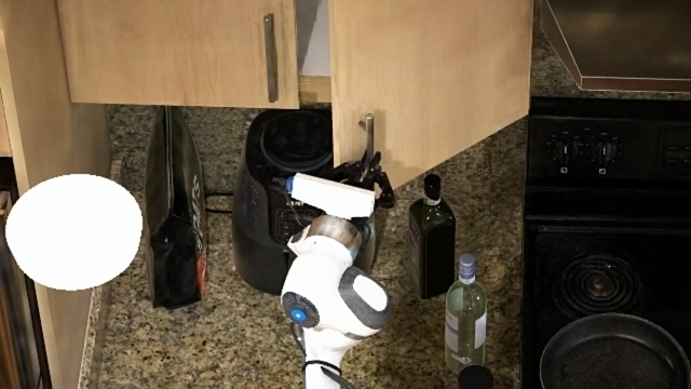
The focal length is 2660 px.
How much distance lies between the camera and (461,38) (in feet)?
14.44

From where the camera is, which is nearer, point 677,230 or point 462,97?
point 462,97

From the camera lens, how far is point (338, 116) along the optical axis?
4.33m

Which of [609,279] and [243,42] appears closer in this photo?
[243,42]

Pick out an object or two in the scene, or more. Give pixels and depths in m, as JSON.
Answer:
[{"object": "dark bottle", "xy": [424, 227], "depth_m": 4.991}, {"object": "clear bottle", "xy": [463, 319], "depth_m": 4.901}]

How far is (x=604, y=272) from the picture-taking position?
5.11 m

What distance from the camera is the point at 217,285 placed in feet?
17.02

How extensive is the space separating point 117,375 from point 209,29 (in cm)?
82.6

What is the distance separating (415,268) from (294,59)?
0.68m

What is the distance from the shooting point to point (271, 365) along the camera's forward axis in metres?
5.06

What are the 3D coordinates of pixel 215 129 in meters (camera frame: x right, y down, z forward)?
(-0.254, -0.127, 5.193)

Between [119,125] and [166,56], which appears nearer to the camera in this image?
[166,56]

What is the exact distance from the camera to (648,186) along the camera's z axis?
16.856 ft

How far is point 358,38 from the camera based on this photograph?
4228 mm

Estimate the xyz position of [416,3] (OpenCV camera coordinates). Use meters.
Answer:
(0.113, -0.305, 4.262)

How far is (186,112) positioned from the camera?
5162 millimetres

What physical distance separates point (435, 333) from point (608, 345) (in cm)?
33.9

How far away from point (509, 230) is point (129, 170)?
76.5 cm
